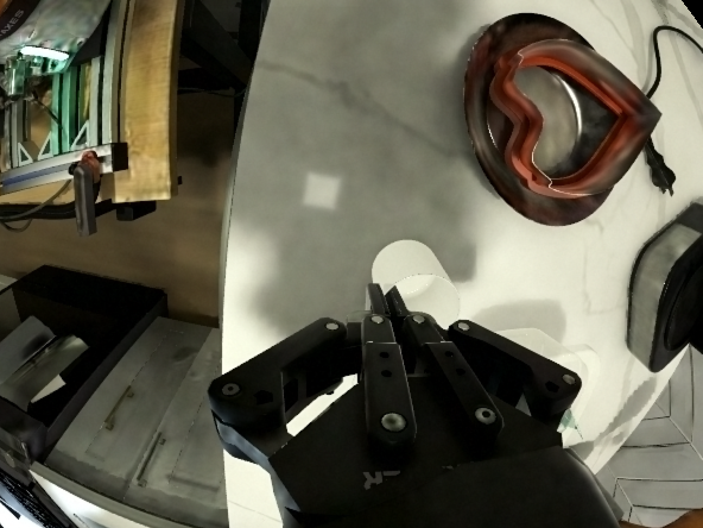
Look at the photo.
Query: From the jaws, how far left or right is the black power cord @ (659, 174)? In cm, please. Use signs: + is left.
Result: -25.7
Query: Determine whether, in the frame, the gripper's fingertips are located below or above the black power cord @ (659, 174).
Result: below
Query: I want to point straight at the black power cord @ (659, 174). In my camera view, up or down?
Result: up
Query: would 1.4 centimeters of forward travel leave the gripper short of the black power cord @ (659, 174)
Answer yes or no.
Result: yes
